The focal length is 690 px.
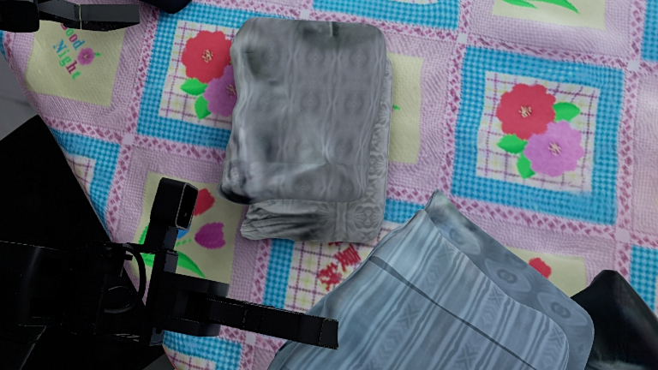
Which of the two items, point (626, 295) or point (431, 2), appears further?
point (431, 2)

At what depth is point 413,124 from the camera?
0.973 metres

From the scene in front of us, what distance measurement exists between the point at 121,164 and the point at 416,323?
0.577m

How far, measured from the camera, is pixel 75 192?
1391 mm

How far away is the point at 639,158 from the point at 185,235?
2.084 ft

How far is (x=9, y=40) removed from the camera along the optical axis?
43.43 inches

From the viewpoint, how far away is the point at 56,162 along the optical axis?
1.412m

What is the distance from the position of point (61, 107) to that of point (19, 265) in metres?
0.461

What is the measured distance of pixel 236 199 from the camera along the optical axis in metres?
0.919

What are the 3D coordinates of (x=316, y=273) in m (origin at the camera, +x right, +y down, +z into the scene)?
(-0.017, 0.122, 0.947)

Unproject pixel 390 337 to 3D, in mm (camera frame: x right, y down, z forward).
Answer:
(57, 141, 640)

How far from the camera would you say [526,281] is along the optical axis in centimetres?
71.1

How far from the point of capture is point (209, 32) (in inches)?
41.31

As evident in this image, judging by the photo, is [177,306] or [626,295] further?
[626,295]

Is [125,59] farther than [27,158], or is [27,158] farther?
[27,158]

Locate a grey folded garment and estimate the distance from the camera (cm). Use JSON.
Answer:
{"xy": [286, 135], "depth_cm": 93.7}

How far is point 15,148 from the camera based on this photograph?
1.432m

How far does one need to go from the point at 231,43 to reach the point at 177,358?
1.534 ft
